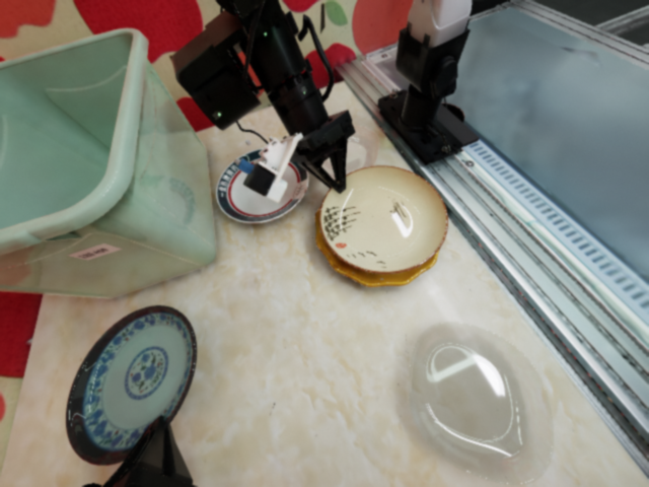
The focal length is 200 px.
> Along the viewing direction, how far away is the clear plate near (491, 399)? A rough figure will do.
approximately 23 centimetres
> Along the viewing direction, how far away is the cream plate near (366, 224)? A rough figure will do.
approximately 31 centimetres
> Along the viewing direction, how far away is the small blue patterned plate near (107, 416)? A rough figure will do.
approximately 22 centimetres
> Along the viewing direction, how far away is point (544, 178)? A rough figure will do.
approximately 34 centimetres
> Along the viewing direction, how far away is point (72, 406)? A rough figure will do.
approximately 22 centimetres
> Along the viewing direction, how far away is point (181, 329)? A rough figure will do.
approximately 25 centimetres
